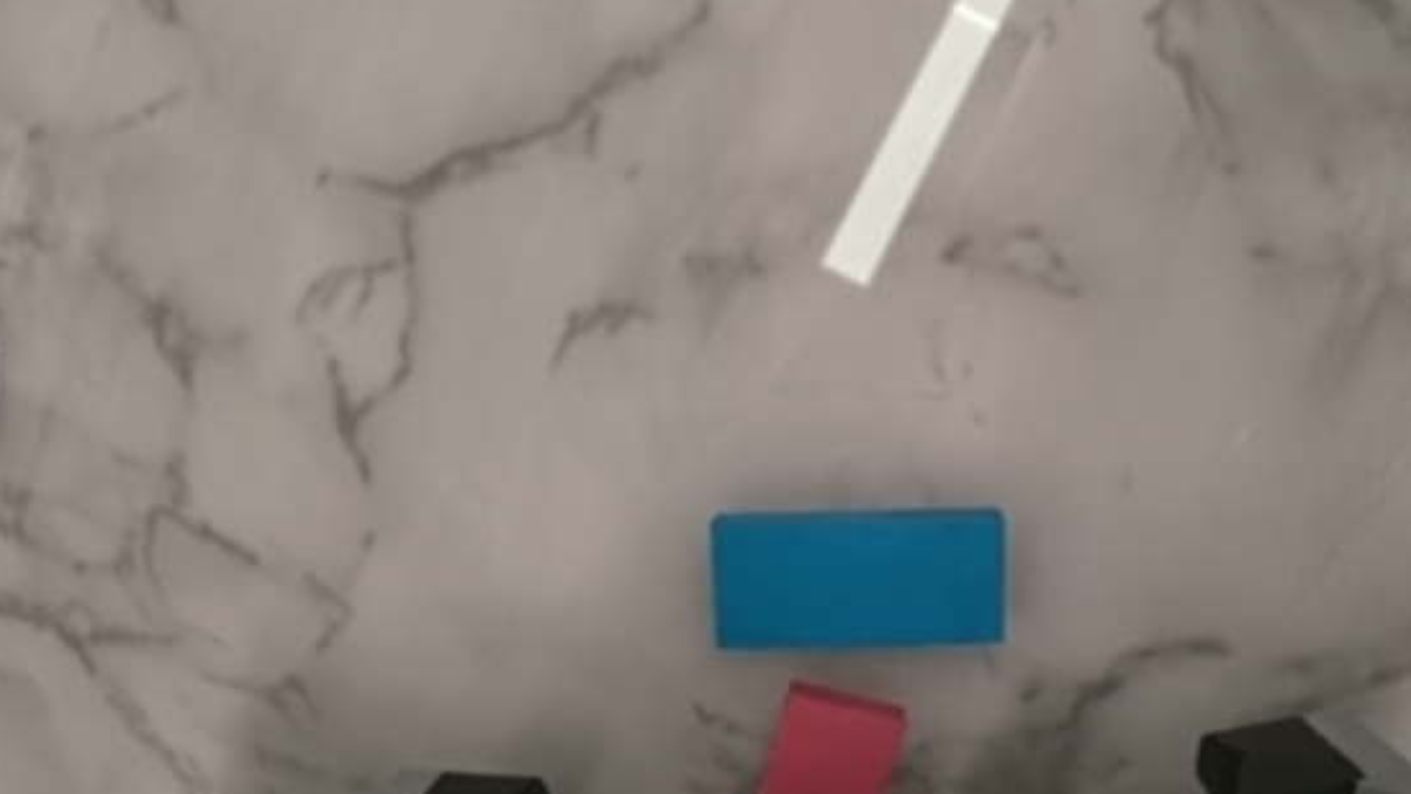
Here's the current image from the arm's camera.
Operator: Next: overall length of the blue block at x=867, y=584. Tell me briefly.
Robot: 1.7 inches, roughly.
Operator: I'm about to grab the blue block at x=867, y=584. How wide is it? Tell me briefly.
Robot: Close to 0.8 inches.
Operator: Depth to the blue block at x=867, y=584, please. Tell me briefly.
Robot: 5.4 inches.
